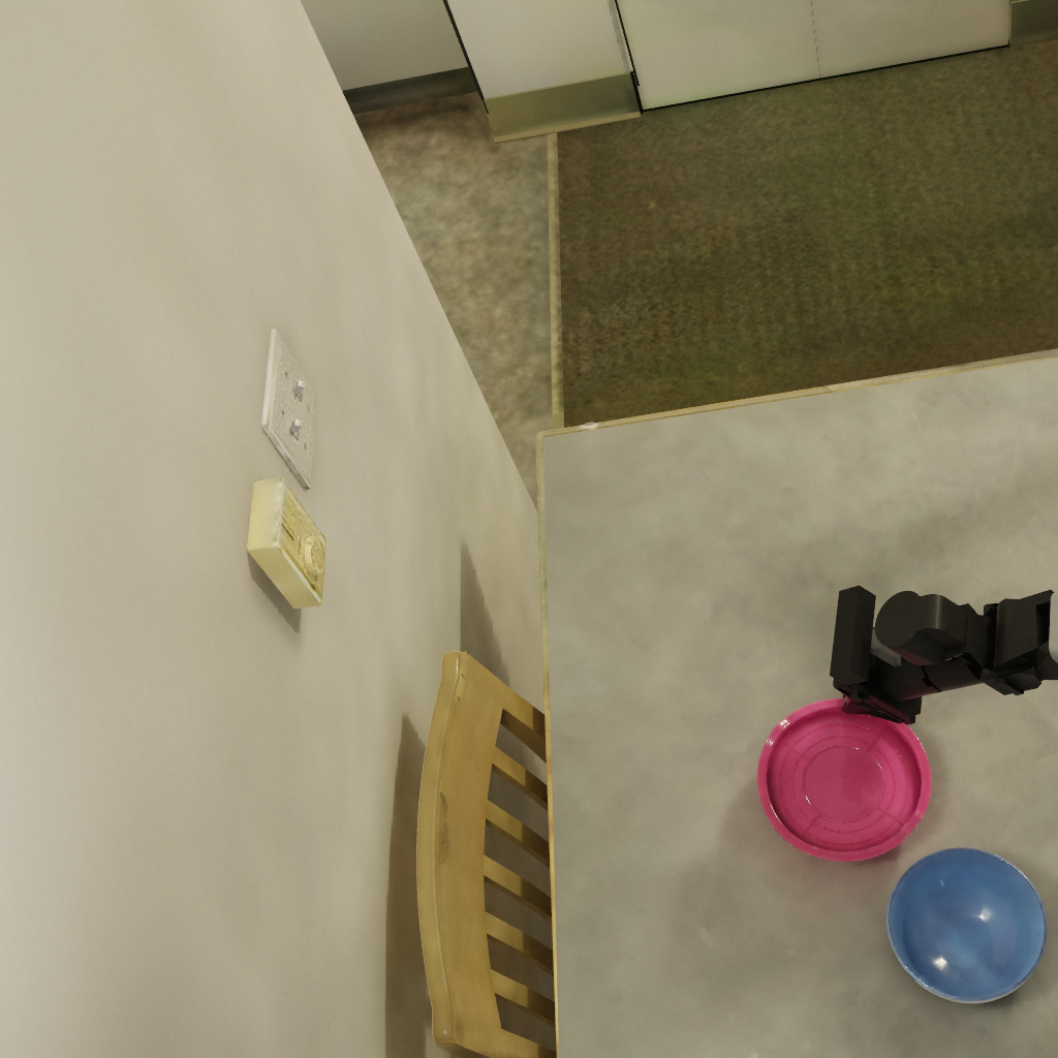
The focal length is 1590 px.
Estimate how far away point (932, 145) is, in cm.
305.7
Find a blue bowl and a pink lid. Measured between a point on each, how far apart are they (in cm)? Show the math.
Blue bowl: at (938, 920), depth ≈ 158.2 cm
Pink lid: at (822, 792), depth ≈ 164.1 cm
Difference across the image ≈ 15.7 cm
Depth difference = 164.1 - 158.2 = 5.9 cm
Distance = sqrt(difference across the image^2 + depth difference^2) = sqrt(15.7^2 + 5.9^2) = 16.8 cm
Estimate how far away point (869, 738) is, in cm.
166.0
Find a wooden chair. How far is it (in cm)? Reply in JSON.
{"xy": [446, 759], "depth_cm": 166.2}
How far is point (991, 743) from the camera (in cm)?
166.7
